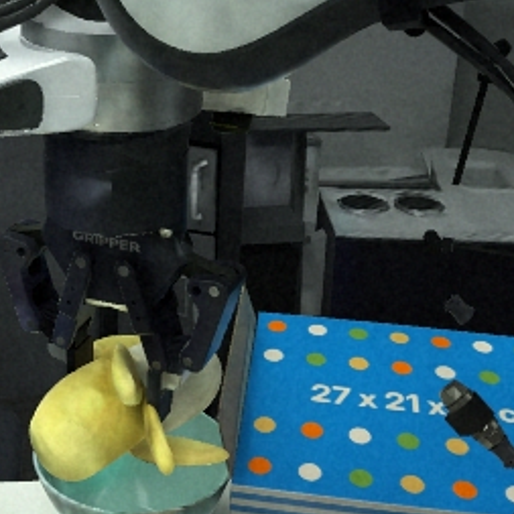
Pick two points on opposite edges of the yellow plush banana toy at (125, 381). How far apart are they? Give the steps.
True size ≈ 7.4 cm
Opposite edges: (122, 335), (130, 454)
Apparent size = √((130 - 122)² + (454 - 335)²) = 119 px
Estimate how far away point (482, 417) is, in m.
0.478
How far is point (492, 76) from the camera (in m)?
0.347
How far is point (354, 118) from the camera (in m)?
2.459
